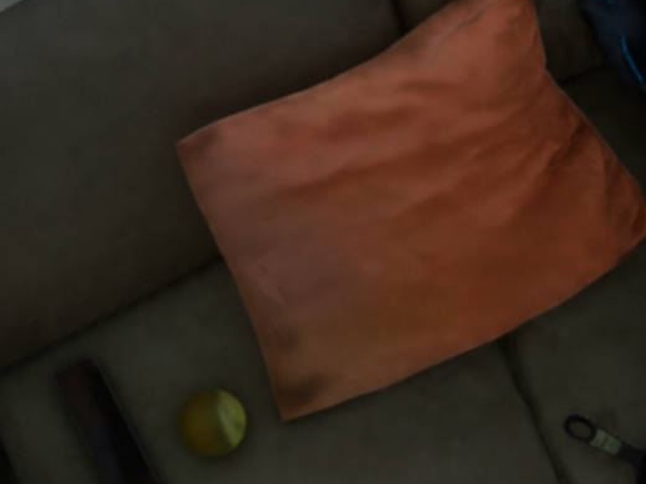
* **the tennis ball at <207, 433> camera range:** 1.95m
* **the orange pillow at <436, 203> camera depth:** 1.87m
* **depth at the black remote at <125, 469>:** 1.99m
